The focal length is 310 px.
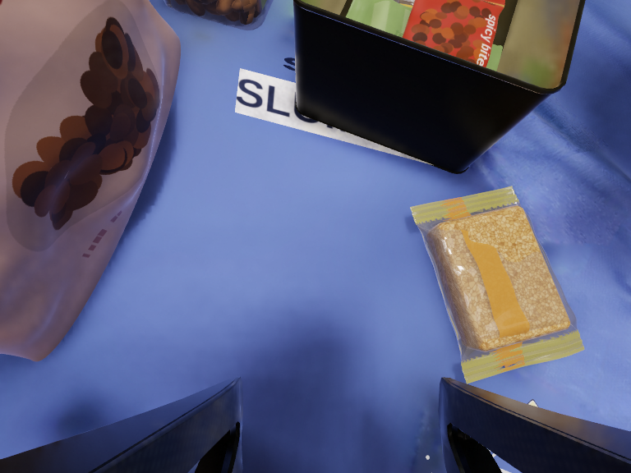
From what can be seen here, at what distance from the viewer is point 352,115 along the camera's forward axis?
0.629 feet

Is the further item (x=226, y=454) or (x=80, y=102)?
(x=80, y=102)

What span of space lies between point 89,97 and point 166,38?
10.5 centimetres

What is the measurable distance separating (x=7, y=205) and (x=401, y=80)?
0.551 feet

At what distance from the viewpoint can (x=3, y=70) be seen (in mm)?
92

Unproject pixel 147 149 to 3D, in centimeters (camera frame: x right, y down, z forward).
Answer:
(-8.9, -4.6, 16.4)

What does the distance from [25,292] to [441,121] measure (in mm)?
213

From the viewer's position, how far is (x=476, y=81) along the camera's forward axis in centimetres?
13.8

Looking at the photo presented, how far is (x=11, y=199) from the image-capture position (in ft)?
0.34

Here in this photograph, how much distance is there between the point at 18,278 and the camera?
123 millimetres

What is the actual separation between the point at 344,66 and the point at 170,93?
0.392ft

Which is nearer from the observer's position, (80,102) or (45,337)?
(80,102)

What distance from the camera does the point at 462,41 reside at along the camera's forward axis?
17.5cm

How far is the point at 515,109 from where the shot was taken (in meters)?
0.14

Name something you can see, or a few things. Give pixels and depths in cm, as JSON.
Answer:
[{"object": "snack packet", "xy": [490, 317], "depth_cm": 16.1}]

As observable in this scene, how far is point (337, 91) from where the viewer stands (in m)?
0.18

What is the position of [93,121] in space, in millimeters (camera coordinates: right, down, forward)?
(-89, -46, 124)

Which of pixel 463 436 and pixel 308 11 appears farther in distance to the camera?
pixel 308 11
